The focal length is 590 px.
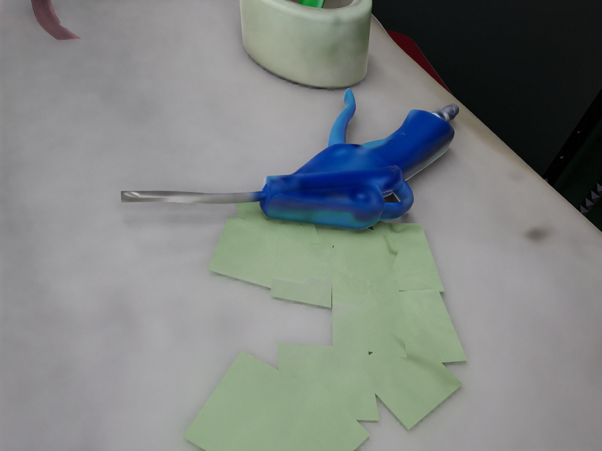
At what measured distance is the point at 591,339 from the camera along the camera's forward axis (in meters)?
0.345

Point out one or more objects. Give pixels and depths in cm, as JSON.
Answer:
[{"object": "blue air blow gun", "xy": [380, 170], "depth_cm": 36.7}, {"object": "green paper scrap", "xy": [241, 253], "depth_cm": 32.6}]

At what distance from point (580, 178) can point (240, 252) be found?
0.612m

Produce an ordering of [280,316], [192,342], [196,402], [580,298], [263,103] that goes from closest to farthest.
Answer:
[196,402]
[192,342]
[280,316]
[580,298]
[263,103]

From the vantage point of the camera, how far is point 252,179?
376 millimetres

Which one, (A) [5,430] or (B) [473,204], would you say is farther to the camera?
(B) [473,204]

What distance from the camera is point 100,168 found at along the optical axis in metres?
0.351

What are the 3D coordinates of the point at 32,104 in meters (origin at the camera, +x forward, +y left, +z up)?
(0.378, 0.171, 0.077)

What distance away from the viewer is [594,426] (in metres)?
0.301

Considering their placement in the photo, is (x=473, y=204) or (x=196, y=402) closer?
(x=196, y=402)

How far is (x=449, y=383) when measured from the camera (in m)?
0.296

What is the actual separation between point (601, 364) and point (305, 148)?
226mm

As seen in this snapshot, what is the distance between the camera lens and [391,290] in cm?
33.2

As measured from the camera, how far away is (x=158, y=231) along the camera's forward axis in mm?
326

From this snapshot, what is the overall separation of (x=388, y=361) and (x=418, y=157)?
0.516 feet

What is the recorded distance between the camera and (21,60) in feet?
1.339

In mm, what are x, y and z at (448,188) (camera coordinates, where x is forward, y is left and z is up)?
(418, -104, 26)
